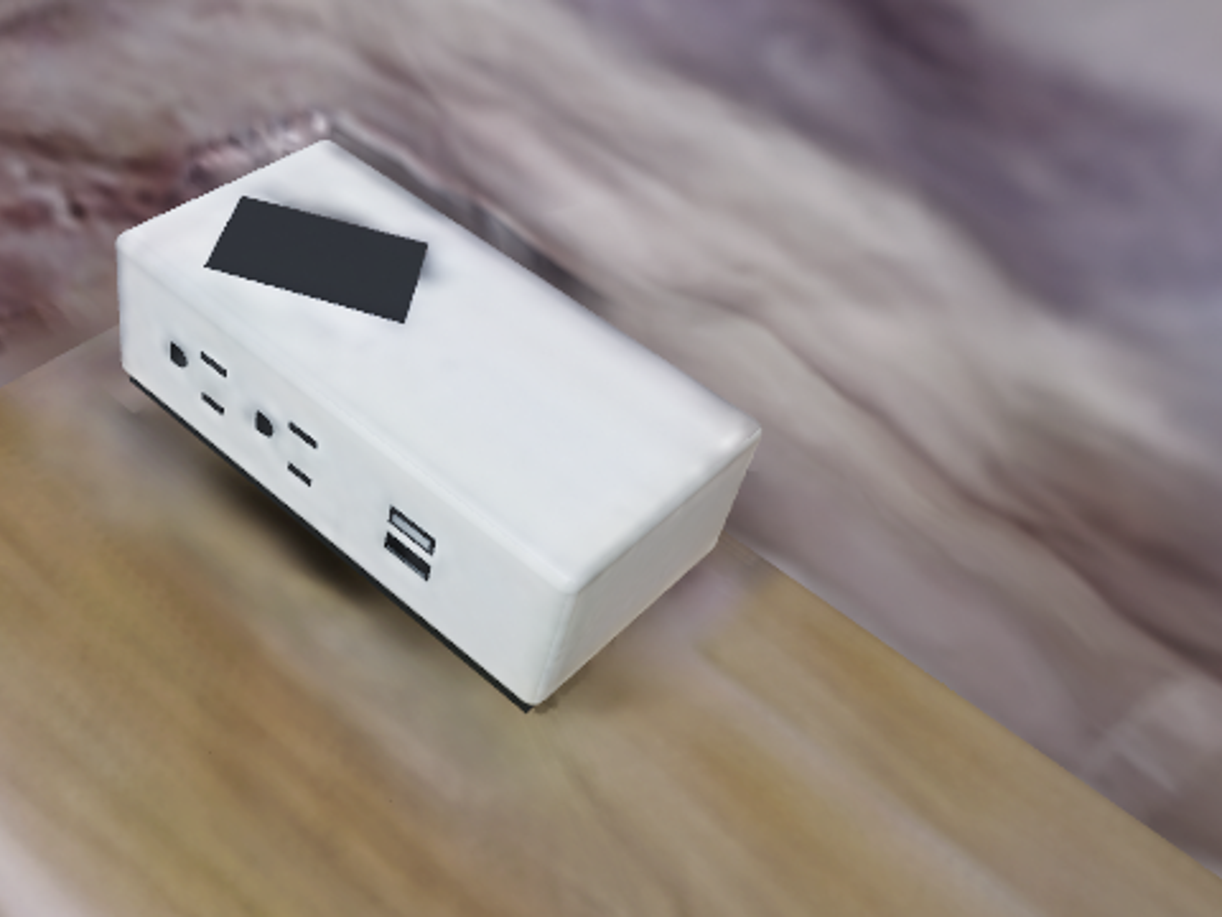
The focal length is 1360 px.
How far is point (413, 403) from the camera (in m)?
0.288
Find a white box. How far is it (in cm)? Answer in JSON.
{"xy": [538, 452], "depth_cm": 28.2}
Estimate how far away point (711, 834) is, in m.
0.279
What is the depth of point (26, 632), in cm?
29.5
